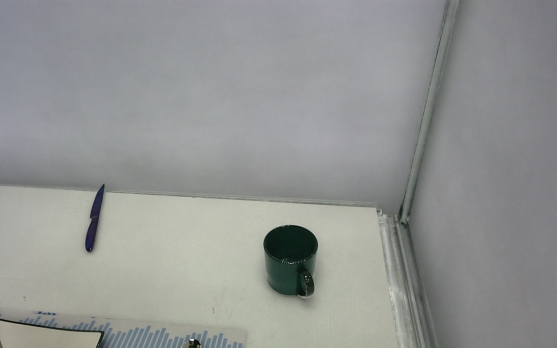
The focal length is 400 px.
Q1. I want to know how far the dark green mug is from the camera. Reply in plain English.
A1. It's 70.7 cm away.

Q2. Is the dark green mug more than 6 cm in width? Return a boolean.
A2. True

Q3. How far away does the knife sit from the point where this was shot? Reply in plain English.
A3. The knife sits about 77.8 cm away.

